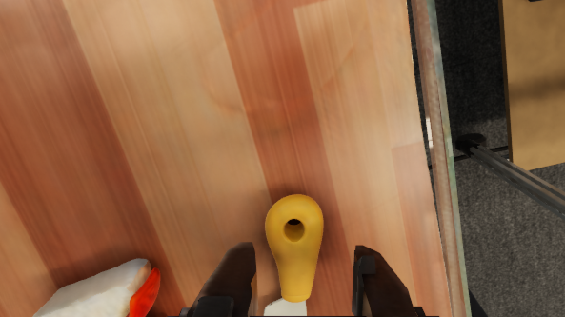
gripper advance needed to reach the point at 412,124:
19 millimetres
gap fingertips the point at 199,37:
112 millimetres
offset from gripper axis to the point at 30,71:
115 millimetres left, 88 millimetres up
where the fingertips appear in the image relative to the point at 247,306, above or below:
above
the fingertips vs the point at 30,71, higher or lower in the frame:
lower
